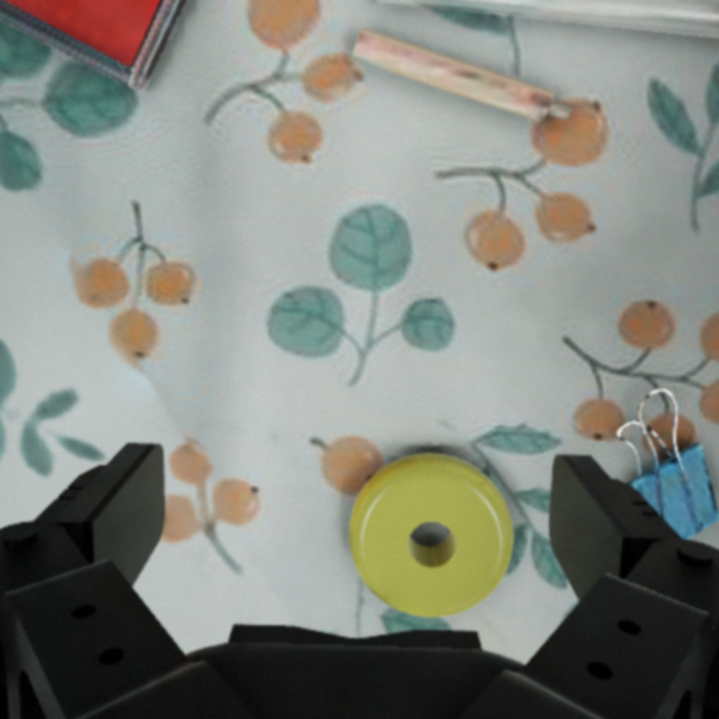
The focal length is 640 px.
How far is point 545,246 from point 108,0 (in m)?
0.192

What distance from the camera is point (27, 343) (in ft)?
0.879

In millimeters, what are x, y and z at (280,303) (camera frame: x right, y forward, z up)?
(-32, 261, 26)

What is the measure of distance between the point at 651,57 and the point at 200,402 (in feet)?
0.738

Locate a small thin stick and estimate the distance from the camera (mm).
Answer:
(521, 102), 230 mm

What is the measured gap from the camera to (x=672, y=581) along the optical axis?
0.095m

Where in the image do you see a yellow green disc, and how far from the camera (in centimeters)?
(422, 489), 25.8 centimeters

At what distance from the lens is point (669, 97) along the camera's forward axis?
0.784 ft

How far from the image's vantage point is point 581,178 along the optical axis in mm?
247

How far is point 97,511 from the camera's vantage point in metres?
0.111

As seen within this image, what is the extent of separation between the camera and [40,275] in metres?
0.261

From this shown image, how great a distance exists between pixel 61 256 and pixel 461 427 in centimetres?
17.8

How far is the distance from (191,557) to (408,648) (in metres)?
0.223

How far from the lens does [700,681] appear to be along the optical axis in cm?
8.2

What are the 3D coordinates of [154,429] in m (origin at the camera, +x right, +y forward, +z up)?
(-0.085, 0.274, -0.026)

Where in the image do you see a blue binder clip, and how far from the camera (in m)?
(681, 483), 0.263 m

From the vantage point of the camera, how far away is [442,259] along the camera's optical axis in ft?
0.837
